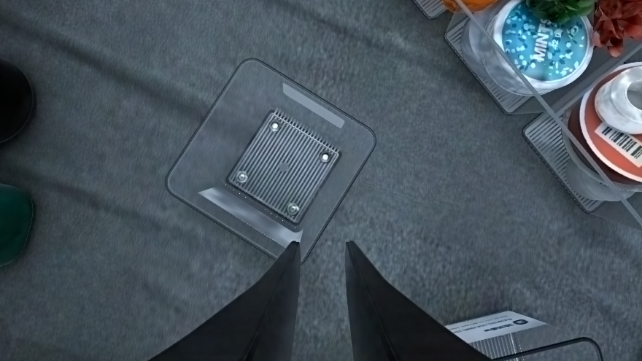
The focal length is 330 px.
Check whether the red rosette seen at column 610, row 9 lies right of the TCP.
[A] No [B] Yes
[B] Yes
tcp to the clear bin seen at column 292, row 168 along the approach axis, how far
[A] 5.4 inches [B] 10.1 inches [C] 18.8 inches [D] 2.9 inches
[A] 5.4 inches
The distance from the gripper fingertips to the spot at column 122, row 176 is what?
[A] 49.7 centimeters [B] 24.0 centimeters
[B] 24.0 centimeters
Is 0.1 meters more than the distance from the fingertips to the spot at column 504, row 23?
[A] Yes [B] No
[B] No
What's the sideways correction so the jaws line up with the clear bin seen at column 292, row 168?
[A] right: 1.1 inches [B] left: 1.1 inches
[B] left: 1.1 inches
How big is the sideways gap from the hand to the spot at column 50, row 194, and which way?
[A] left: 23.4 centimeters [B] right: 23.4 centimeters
[A] left: 23.4 centimeters
